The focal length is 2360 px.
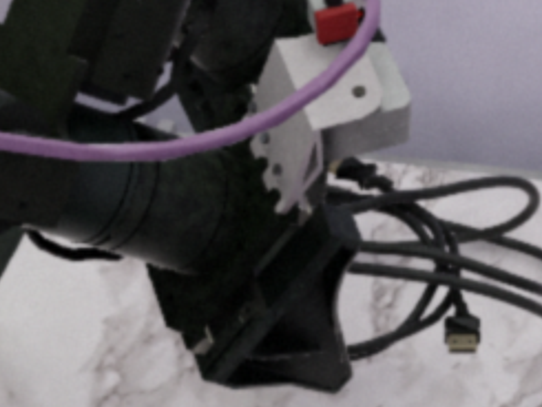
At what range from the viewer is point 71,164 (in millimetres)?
941

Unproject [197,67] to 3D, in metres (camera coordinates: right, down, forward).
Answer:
(-0.036, -0.067, 1.175)

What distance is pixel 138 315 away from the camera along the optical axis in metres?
1.34

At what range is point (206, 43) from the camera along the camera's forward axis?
1125mm

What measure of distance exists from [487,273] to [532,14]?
0.30 metres

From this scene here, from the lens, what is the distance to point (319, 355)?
1.08 meters

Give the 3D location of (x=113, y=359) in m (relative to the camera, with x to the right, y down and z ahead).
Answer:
(-0.087, 0.086, 1.307)

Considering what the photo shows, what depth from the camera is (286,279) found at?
3.317 feet

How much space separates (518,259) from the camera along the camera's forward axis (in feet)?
4.46

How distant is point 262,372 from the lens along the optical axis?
1.07 m

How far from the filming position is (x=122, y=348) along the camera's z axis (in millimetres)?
1314
